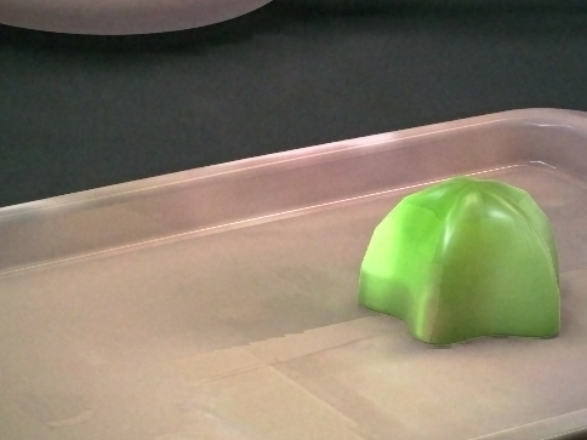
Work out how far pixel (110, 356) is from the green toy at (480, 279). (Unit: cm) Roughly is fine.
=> Roughly 7cm in a straight line.
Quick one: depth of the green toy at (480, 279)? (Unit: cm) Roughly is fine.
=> It's roughly 54cm from the lens.
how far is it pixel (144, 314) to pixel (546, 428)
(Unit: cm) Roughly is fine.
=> About 10cm.
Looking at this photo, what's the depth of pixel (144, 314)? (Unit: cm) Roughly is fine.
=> Pixel (144, 314) sits about 55cm away.
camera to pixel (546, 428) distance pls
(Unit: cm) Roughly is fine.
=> Depth: 48cm.
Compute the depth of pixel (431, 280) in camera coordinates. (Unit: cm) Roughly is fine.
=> Around 54cm.
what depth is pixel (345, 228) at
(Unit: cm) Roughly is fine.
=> I'd say 60cm.
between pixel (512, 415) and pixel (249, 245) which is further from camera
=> Pixel (249, 245) is deeper.
